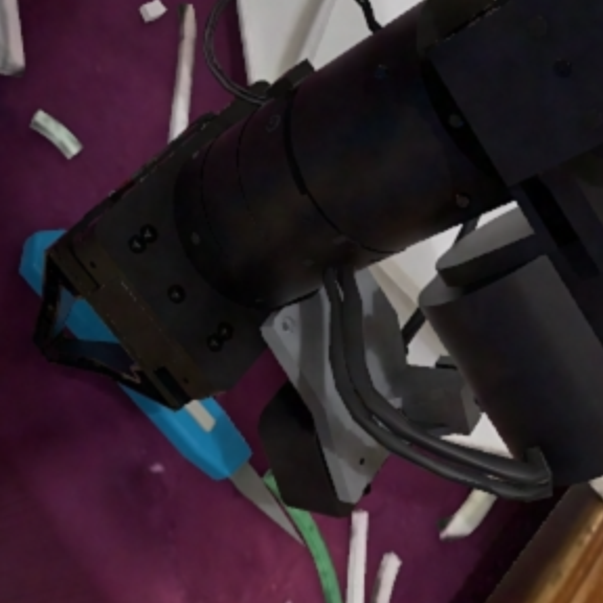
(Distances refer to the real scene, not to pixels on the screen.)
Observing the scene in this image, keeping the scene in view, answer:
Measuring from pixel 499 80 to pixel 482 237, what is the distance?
0.075 meters

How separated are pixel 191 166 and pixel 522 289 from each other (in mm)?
113

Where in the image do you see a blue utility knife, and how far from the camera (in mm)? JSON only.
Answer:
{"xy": [185, 430], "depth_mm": 461}

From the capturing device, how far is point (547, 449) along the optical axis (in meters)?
0.298

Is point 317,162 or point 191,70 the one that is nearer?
point 317,162

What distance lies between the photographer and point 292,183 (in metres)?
0.303

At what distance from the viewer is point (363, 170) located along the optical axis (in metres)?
0.287

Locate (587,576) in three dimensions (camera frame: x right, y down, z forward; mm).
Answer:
(129, 124, 523)

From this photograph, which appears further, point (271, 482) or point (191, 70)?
point (191, 70)

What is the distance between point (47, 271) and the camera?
14.13 inches

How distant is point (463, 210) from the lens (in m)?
0.290

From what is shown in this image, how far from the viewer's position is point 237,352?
343mm

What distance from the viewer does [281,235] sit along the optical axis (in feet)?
1.033

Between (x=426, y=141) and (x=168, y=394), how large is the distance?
0.129m

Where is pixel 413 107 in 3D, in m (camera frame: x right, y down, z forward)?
(0.027, -0.047, 0.271)

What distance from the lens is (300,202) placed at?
0.998 ft

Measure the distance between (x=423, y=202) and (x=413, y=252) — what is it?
0.231 metres

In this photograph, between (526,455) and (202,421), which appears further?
(202,421)
